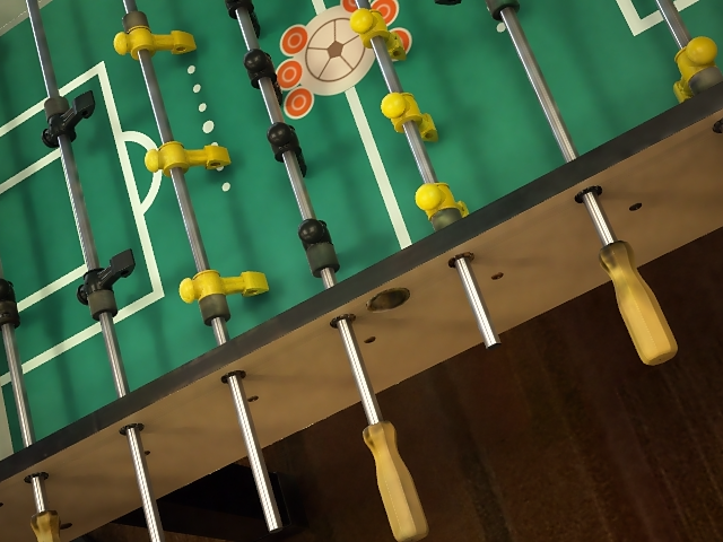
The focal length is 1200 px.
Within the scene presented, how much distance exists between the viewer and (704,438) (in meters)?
1.892

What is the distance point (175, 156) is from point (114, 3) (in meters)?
0.363

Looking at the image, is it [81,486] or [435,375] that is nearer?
[81,486]

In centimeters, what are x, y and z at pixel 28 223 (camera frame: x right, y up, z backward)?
(-46.6, 6.7, -167.1)

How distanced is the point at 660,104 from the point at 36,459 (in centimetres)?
82.1

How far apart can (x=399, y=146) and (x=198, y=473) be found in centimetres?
54.4

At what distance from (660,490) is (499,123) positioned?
81.0cm

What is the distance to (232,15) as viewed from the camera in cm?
148.9

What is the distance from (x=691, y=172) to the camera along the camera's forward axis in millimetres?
1240

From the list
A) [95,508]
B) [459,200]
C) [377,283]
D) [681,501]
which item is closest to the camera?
[377,283]

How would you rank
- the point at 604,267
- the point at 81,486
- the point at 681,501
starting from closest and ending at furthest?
1. the point at 604,267
2. the point at 81,486
3. the point at 681,501

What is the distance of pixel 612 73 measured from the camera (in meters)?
1.314

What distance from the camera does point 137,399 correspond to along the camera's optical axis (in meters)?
1.367

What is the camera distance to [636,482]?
1.923 meters

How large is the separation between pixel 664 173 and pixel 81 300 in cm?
72.0

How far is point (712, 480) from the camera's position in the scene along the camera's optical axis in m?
1.870

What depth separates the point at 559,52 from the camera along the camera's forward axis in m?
1.351

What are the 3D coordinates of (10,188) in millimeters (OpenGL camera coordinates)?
(-502, 119, -1705)

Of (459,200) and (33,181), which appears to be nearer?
(459,200)

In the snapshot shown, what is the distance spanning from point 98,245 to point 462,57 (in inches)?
21.76

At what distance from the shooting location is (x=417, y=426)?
83.75 inches

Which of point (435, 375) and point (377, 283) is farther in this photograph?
point (435, 375)

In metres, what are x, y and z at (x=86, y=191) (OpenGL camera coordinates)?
(-0.377, 0.109, -1.635)
